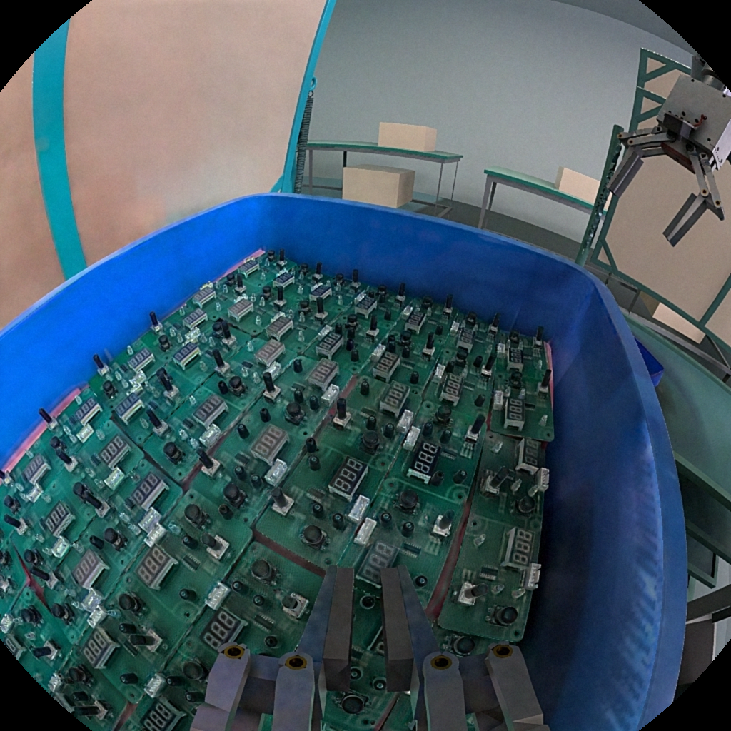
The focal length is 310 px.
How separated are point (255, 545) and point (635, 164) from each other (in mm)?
503

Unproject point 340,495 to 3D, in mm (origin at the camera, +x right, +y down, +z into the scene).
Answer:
(-15, 76, 173)

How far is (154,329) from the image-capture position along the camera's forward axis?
0.257m

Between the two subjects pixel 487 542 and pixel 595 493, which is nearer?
pixel 595 493

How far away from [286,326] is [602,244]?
89.8 centimetres

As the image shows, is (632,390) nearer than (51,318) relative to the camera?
Yes

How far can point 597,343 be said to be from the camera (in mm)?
190

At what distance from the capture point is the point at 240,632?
0.108 metres

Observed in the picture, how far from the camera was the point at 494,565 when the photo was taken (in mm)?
142

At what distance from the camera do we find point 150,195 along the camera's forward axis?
28.8 cm

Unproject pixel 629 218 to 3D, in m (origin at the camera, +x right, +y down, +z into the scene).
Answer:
(0.700, -0.390, 0.558)

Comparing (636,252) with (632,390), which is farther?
(636,252)

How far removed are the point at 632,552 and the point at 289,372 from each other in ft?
0.807

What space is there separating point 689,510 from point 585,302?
0.694 m

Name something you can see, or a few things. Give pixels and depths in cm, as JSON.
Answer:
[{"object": "circuit panel", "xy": [191, 527], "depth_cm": 14.5}]

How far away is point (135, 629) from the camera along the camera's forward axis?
0.304ft

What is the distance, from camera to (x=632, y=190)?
1.659ft

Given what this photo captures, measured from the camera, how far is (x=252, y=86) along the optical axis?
0.987 feet
